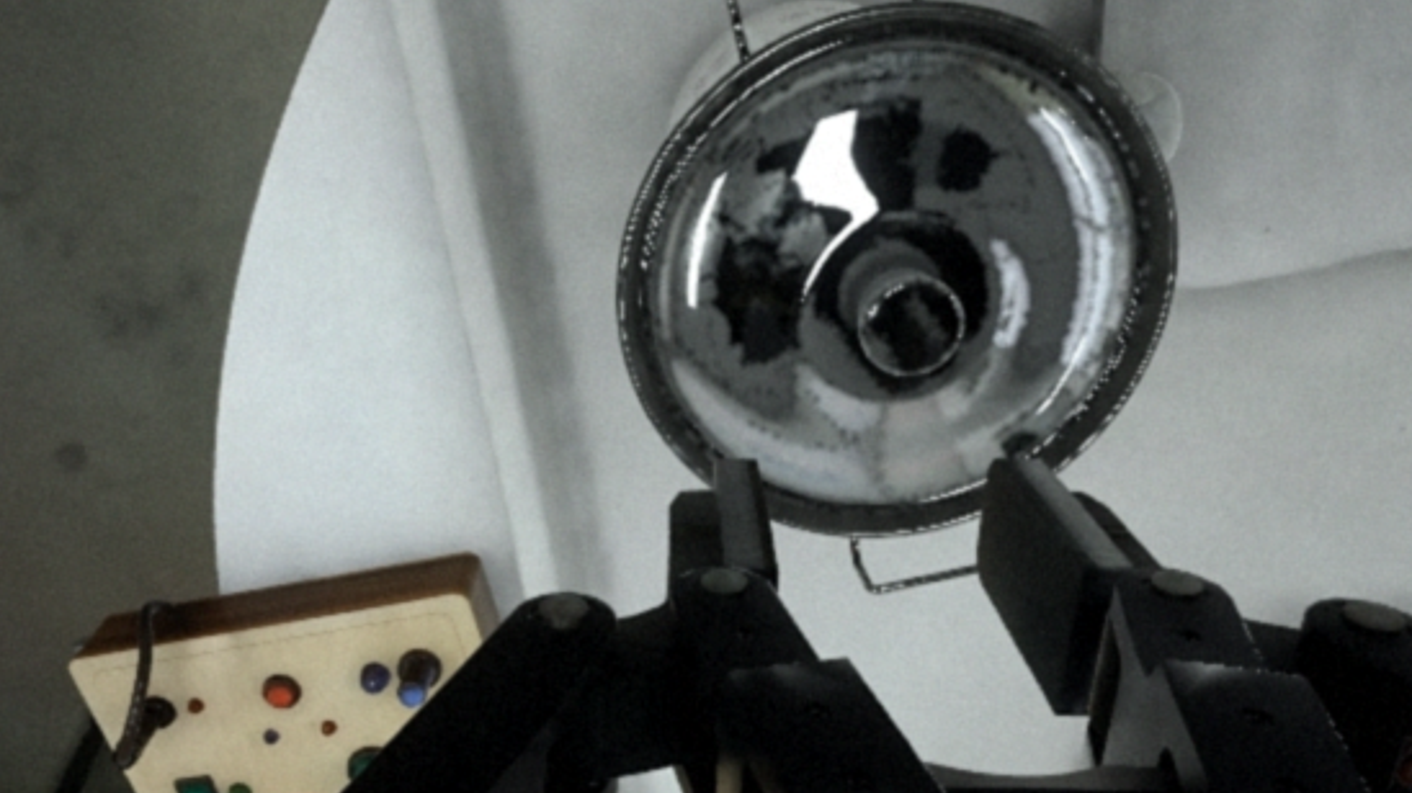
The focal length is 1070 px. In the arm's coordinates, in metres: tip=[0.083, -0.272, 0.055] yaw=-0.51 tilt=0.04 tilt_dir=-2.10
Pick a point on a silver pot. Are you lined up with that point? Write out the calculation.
Silver pot: at (936, 9)
Going straight down, the gripper lands at: (833, 423)
Offset right in the image ≈ 0.012 m
Offset up in the image ≈ 0.071 m
Image right, in the arm's axes = (cos(yaw), sin(yaw)) = (cos(-0.51), sin(-0.51)) = (0.873, -0.488)
Image up, in the arm's axes = (-sin(yaw), cos(yaw)) = (0.488, 0.873)
Move = offset right × image right + offset up × image up = 0.012 × (0.873, -0.488) + 0.071 × (0.488, 0.873) = (0.045, 0.056) m
New position = tip + move = (0.083, -0.272) + (0.045, 0.056) = (0.128, -0.216) m
Distance to move = √(0.045² + 0.056²) = 0.072 m
Lined up (within 0.02 m)? 0.072 ≥ 0.02, so no
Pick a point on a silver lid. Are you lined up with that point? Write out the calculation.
Silver lid: at (792, 238)
Going straight down, the gripper lands at: (833, 423)
Offset right in the image ≈ -0.009 m
Offset up in the image ≈ 0.035 m
Image right, in the arm's axes = (cos(yaw), sin(yaw)) = (cos(-0.51), sin(-0.51)) = (0.873, -0.488)
Image up, in the arm's axes = (-sin(yaw), cos(yaw)) = (0.488, 0.873)
Move = offset right × image right + offset up × image up = -0.009 × (0.873, -0.488) + 0.035 × (0.488, 0.873) = (0.009, 0.035) m
New position = tip + move = (0.083, -0.272) + (0.009, 0.035) = (0.092, -0.237) m
Distance to move = √(0.009² + 0.035²) = 0.036 m
Lined up (within 0.02 m)? 0.036 ≥ 0.02, so no
